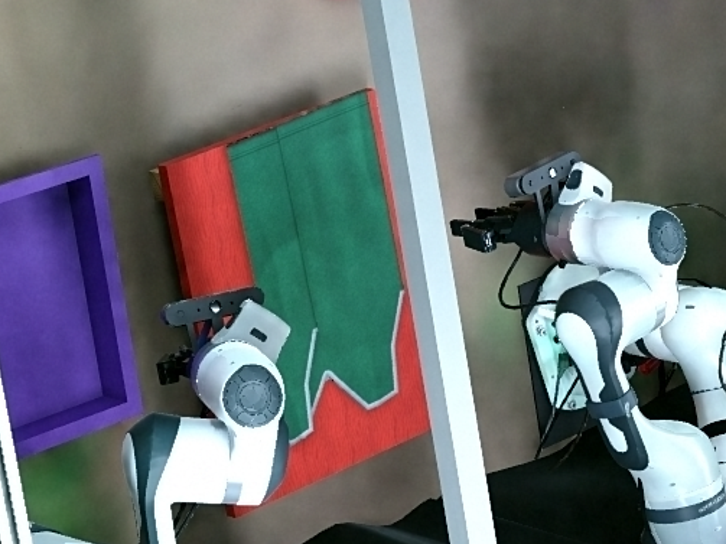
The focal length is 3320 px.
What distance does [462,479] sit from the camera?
3168 millimetres

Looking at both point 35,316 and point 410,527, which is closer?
point 35,316

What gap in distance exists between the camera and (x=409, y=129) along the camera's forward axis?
3.075 meters

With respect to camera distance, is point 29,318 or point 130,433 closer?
point 130,433

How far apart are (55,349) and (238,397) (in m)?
0.663

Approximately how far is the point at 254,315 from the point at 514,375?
3.454ft

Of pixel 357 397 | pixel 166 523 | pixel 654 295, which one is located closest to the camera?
pixel 166 523

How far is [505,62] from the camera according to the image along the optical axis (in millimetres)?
4766

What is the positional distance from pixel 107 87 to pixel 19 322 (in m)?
0.329

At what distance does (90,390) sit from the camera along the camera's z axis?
4362 mm

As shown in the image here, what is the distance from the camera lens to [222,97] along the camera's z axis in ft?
14.602

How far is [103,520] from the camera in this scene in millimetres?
4406

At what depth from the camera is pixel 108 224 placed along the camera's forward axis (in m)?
4.282

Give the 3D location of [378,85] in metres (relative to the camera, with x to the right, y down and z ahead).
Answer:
(0.015, -0.172, 3.076)

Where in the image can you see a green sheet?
(306, 253)

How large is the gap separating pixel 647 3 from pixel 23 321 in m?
1.172

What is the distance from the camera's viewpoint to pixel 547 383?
486.3cm

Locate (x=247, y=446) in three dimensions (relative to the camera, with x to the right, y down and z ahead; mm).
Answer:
(-130, 196, 3735)
